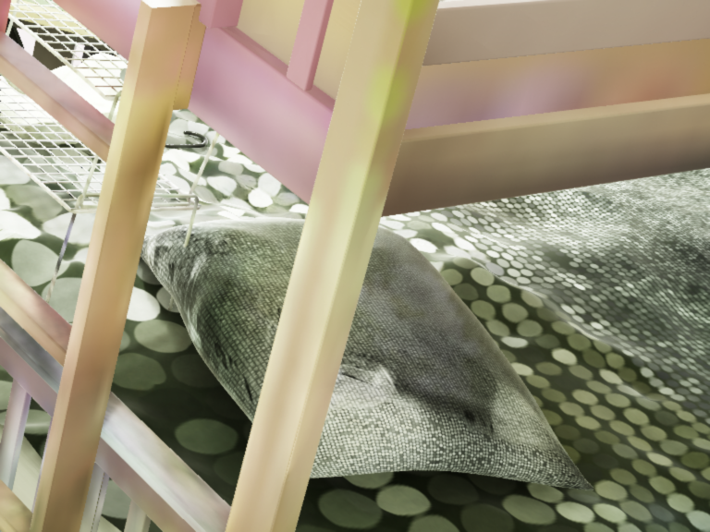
Work out how far the white wire shelf rack at pixel <53, 281> is from the camera's viewpoint. Report lengths in cm.
~351 cm
The spot at <258, 458> is it farther from camera than the spot at <371, 373>? Reply YES or NO.
NO
At what distance from the camera does the spot at <393, 110> appear, in cm?
~254 cm
the depth at the spot at <92, 277>, in cm?
~287 cm
Based on this photo, what's the distance between the spot at <92, 277> and the white wire shelf rack at pixel <53, 281>, in cm?
~65 cm
